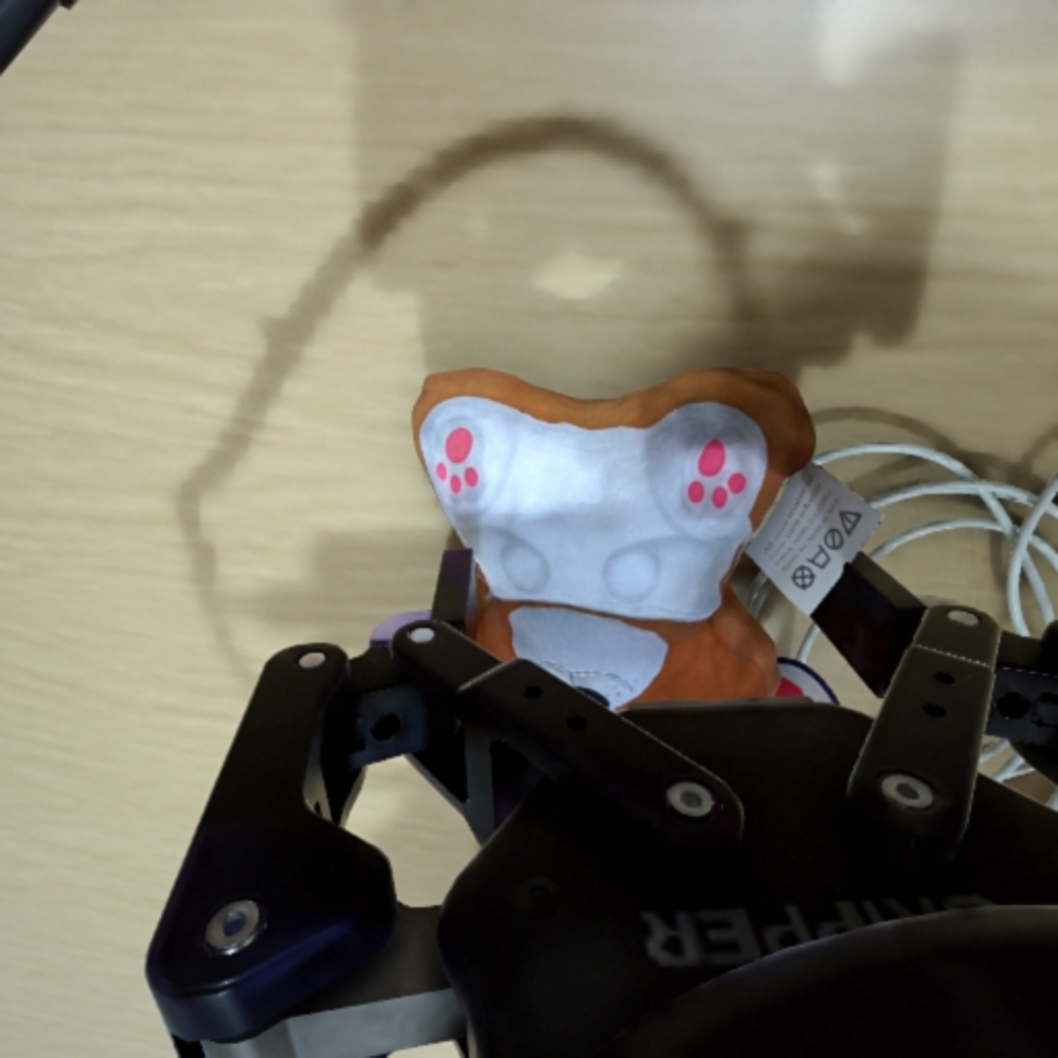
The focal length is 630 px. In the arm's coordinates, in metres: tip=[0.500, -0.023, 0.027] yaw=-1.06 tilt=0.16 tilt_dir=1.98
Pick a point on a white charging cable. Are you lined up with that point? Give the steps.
White charging cable: at (1040, 503)
Where the gripper would land: (629, 508)
Error right in the picture ≈ 0.118 m
Error up in the picture ≈ 0.007 m
Picture right, in the arm's axes = (cos(yaw), sin(yaw)) = (cos(-1.06), sin(-1.06)) = (0.489, -0.872)
Picture up, in the arm's axes = (-sin(yaw), cos(yaw)) = (0.872, 0.489)
Move = error right × picture right + error up × picture up = 0.118 × (0.489, -0.872) + 0.007 × (0.872, 0.489) = (0.064, -0.099) m
New position = tip + move = (0.500, -0.023) + (0.064, -0.099) = (0.564, -0.122) m
Distance to move = √(0.064² + (-0.099)²) = 0.118 m
Lined up (within 0.02 m)? 0.118 ≥ 0.02, so no
